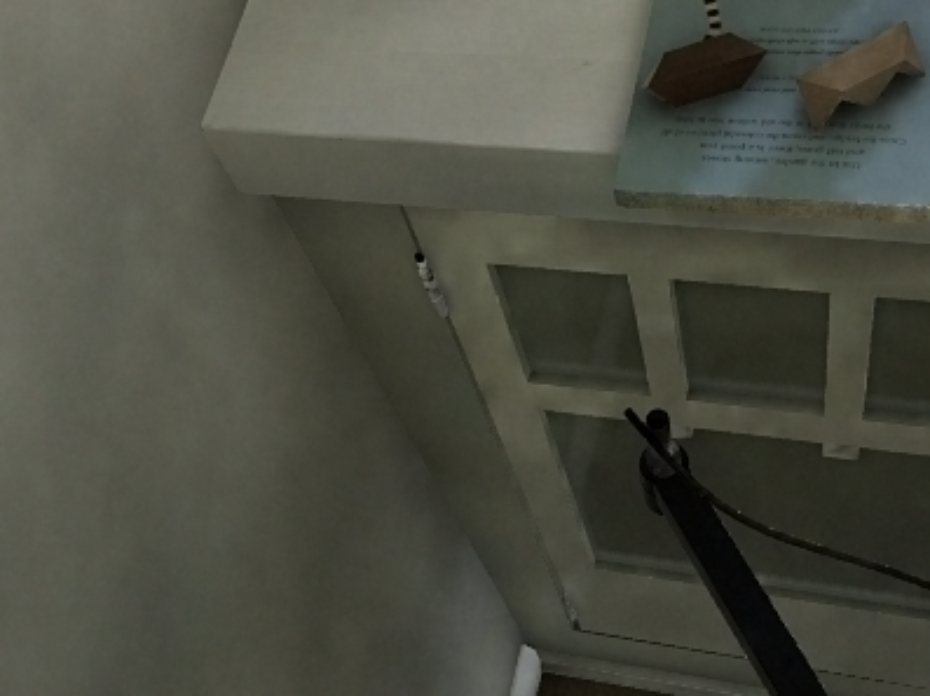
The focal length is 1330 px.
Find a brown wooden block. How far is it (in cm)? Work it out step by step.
Location: (689, 78)
Opposite edges: (642, 88), (768, 50)
Apparent size = √((768 - 642)² + (88 - 50)²) = 132 px
Real size ≈ 6.6 cm
Distance = focal length · real size / apparent size = 1330 · 6.6 / 132 = 66.5 cm
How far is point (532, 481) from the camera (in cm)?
123.0
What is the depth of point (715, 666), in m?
1.610
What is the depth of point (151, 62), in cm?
73.7
